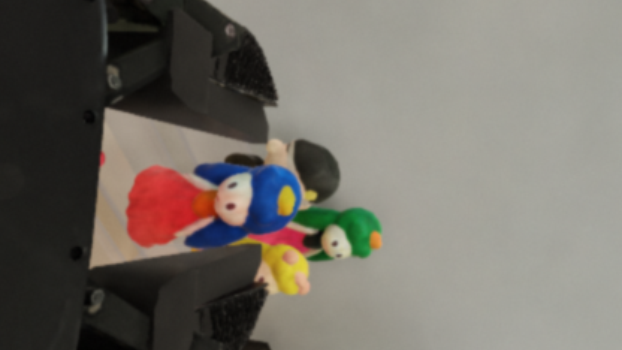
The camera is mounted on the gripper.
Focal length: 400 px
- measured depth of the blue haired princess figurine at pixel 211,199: 231 mm.
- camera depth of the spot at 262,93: 177 mm.
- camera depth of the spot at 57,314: 75 mm.
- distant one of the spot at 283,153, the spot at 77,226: The spot at 283,153.
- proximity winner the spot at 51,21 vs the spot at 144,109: The spot at 51,21.
